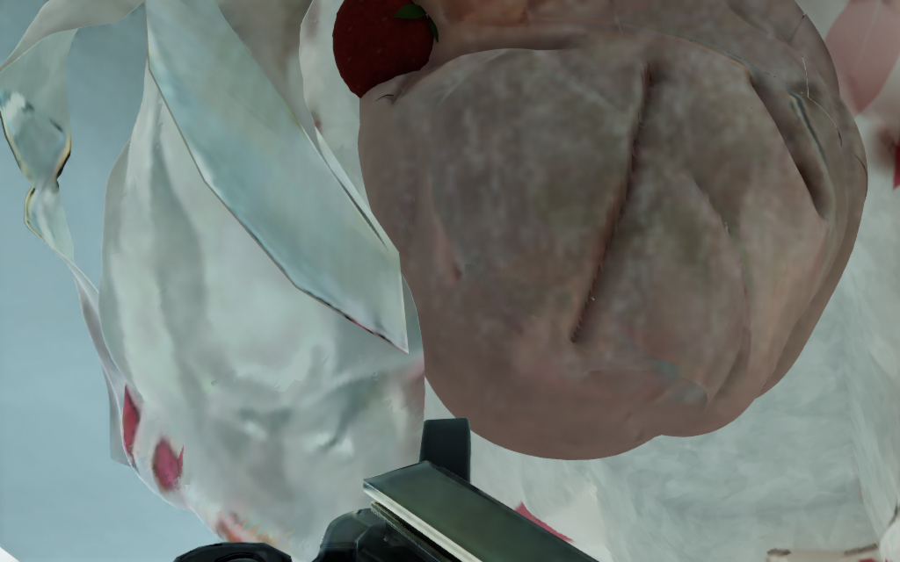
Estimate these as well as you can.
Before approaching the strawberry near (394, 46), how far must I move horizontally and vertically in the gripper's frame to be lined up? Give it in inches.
Go 2.4 inches to the left and 2.7 inches up.
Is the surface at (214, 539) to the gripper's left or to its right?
Left, as far as I can tell.
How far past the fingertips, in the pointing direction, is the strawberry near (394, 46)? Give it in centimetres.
17.1 centimetres from the fingertips.
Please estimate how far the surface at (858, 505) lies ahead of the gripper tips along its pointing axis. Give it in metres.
0.307 metres more.
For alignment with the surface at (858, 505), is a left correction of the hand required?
no
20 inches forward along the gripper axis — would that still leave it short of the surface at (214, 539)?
no
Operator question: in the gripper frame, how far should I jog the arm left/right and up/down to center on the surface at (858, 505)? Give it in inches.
The in-plane displacement from the gripper axis to the surface at (858, 505) amounts to 6.6 inches to the right and 6.4 inches down.
